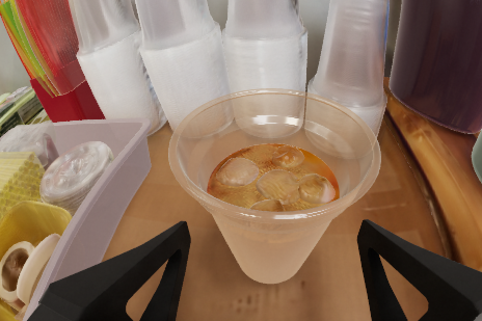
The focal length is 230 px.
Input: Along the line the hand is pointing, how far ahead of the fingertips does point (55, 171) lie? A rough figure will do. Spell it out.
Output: Seven centimetres.
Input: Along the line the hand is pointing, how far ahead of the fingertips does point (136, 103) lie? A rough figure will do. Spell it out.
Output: Sixteen centimetres.
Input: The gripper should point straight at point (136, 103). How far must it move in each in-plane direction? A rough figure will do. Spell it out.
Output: Sixteen centimetres left, four centimetres up.
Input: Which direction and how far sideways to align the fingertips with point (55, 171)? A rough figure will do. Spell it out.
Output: Twenty-four centimetres left.
